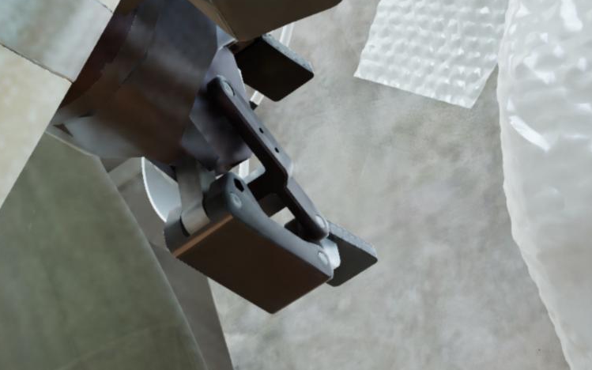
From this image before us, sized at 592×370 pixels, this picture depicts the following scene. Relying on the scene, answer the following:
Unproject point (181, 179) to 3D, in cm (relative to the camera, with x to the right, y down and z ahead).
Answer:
(-3.8, -0.2, 54.0)

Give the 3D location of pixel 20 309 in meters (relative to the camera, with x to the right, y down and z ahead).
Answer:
(-0.132, 0.060, 0.782)

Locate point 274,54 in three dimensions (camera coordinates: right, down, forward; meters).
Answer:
(-0.008, -0.051, 0.639)

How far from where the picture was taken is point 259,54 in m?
0.637

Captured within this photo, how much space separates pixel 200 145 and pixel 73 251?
284mm

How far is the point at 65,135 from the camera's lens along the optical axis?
53.3 centimetres

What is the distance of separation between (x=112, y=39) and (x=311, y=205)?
0.113 m

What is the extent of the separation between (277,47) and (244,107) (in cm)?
8.2

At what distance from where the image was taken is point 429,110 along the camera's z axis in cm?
82.7

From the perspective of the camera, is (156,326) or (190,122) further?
(156,326)

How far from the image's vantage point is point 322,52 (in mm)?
882

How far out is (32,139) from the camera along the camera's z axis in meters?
0.376

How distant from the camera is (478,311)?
771 mm

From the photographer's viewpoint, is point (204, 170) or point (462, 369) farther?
point (462, 369)

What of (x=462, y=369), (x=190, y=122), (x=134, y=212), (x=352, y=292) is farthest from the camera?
(x=134, y=212)

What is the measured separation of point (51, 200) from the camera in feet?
2.711

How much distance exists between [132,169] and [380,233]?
28.53 inches

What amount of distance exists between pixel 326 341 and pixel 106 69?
13.59 inches

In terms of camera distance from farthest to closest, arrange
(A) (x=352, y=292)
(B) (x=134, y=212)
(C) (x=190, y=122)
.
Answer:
1. (B) (x=134, y=212)
2. (A) (x=352, y=292)
3. (C) (x=190, y=122)

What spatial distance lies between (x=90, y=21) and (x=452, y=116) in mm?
467

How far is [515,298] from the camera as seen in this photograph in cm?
76.1

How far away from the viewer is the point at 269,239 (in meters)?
0.532
